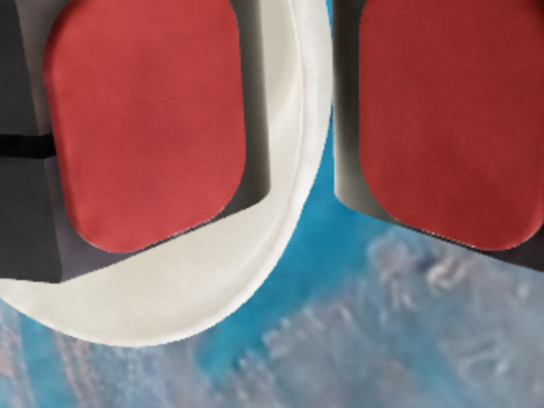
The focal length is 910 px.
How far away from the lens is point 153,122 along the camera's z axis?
0.394 ft

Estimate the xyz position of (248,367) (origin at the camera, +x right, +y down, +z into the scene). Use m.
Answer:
(-0.008, 0.052, 0.285)

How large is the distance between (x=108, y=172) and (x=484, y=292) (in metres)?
0.145

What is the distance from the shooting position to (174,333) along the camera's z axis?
151mm

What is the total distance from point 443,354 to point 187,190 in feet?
0.462

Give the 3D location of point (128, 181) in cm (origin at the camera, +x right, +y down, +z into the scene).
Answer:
(-1.9, -0.3, 12.0)

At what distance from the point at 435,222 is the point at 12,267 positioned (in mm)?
57

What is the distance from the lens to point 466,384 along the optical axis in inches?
9.70

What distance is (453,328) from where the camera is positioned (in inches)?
9.61

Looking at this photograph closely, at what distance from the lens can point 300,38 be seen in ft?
0.400

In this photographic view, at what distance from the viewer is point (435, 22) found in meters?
0.114

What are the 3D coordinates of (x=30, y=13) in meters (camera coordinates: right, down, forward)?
(-0.028, -0.022, 0.107)

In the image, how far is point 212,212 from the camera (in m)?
0.132

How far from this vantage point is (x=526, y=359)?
236 mm

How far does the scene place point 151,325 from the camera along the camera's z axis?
156mm
